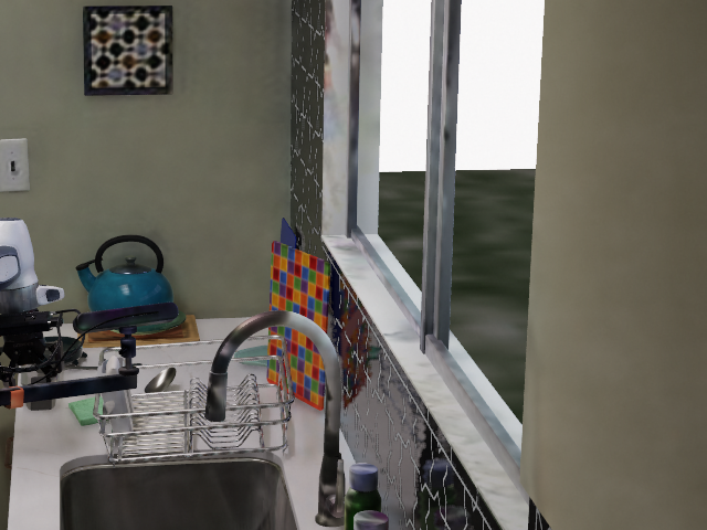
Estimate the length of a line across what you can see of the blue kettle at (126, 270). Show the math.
Physical size ≈ 19.8 cm
Edge pixels: (78, 277), (163, 266)
Apparent size = √((163 − 78)² + (277 − 266)²) = 86 px
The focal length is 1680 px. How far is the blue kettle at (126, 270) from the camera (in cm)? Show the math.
Depth = focal length × physical size ÷ apparent size = 1680 × 19.8 ÷ 86 = 386.8 cm
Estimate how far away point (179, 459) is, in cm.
326.7
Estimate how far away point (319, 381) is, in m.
3.462
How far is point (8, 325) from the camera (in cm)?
308.6
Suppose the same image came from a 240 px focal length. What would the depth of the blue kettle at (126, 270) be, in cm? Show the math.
Depth = focal length × physical size ÷ apparent size = 240 × 19.8 ÷ 86 = 55.3 cm
